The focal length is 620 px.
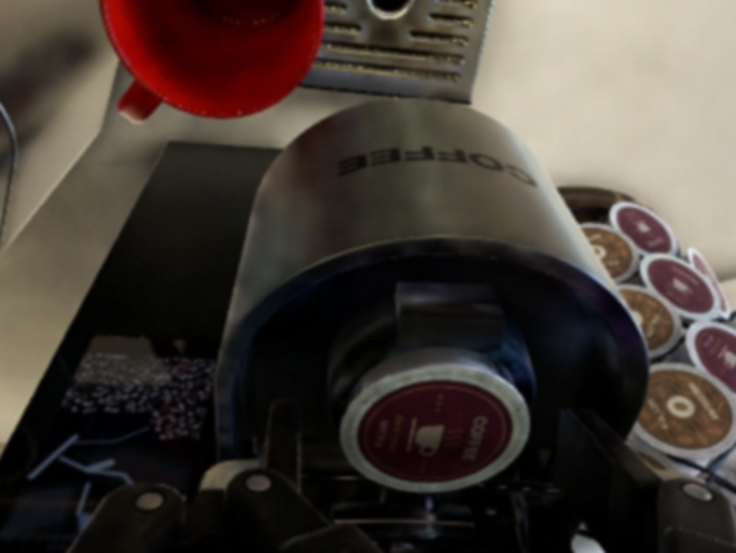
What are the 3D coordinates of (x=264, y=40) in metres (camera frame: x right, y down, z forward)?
(-0.056, -0.127, 0.328)

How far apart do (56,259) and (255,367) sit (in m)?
0.375

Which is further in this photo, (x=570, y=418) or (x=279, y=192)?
(x=279, y=192)

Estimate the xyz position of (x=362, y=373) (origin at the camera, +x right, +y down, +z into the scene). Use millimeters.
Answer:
(-2, 26, 167)

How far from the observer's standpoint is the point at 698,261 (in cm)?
42.5

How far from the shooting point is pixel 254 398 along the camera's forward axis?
0.645ft

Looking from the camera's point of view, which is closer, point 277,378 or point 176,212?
point 277,378

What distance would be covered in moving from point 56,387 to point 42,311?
32.2 cm

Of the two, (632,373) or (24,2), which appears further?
(24,2)

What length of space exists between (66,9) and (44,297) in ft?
0.882

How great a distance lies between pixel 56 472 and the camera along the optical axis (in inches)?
8.31

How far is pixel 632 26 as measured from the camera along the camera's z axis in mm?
408

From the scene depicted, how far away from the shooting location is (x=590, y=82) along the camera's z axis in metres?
0.429

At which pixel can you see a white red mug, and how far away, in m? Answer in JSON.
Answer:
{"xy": [219, 47], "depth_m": 0.319}

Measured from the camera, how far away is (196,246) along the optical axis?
332 millimetres

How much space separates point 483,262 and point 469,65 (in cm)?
24.1

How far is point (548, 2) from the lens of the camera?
39.7cm

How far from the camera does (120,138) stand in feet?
1.420
